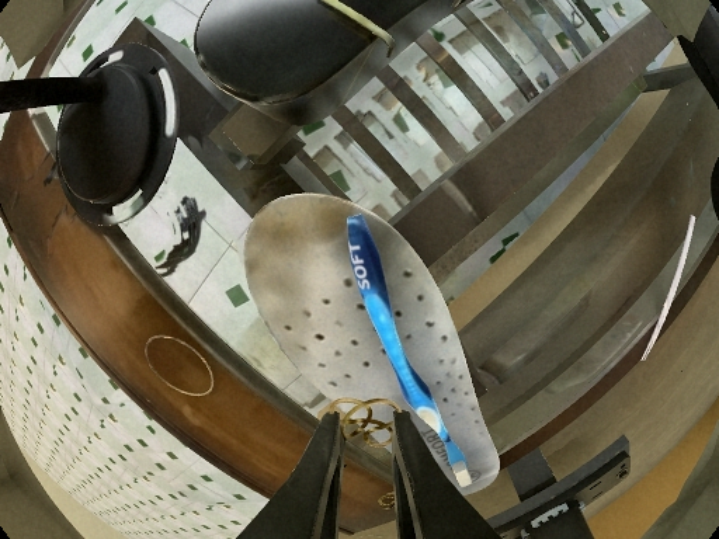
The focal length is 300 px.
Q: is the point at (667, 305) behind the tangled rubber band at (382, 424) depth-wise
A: Yes.
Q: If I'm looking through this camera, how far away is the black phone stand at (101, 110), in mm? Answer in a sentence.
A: It's roughly 93 mm from the lens.
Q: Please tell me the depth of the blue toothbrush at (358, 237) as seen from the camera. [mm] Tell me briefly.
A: Looks like 110 mm.
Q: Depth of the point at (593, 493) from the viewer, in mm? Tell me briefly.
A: 187 mm or so.
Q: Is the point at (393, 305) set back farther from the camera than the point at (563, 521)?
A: No.
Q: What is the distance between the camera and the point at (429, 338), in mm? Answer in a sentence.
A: It's 134 mm away.
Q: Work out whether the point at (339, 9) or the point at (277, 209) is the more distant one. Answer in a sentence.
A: The point at (277, 209) is the farther one.
